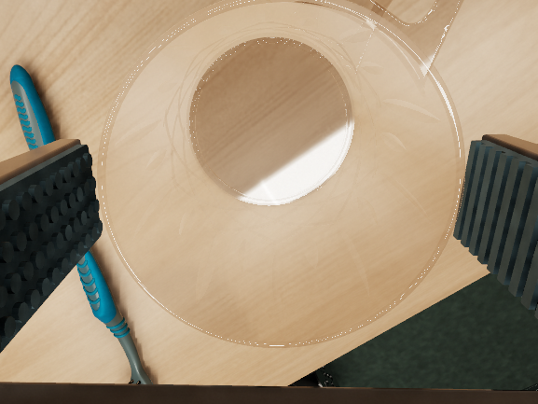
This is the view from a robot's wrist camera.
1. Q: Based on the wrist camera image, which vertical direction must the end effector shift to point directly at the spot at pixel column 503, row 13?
up
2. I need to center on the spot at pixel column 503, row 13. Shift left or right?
right
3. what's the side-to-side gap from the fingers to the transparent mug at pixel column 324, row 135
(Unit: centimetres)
2.2 cm to the right
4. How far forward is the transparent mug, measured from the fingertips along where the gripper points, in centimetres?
7.6 cm
